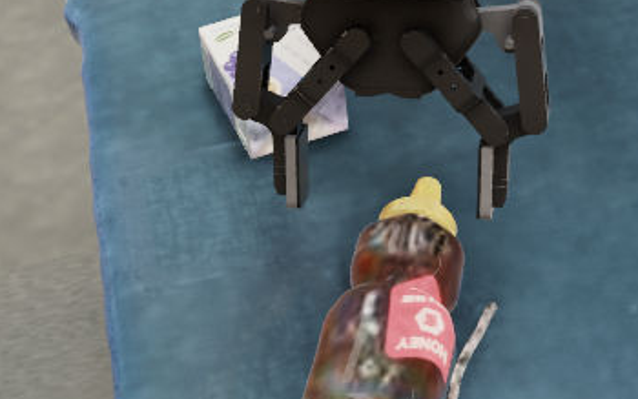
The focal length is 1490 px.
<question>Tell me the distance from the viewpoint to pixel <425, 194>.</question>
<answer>I'd estimate 79.4 centimetres.</answer>
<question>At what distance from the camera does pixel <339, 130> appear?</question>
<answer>The camera is 88.5 centimetres from pixel <339, 130>.</answer>
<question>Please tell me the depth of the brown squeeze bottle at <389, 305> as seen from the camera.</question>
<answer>Approximately 71.7 centimetres.</answer>
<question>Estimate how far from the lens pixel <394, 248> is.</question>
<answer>Maybe 74.6 centimetres.</answer>
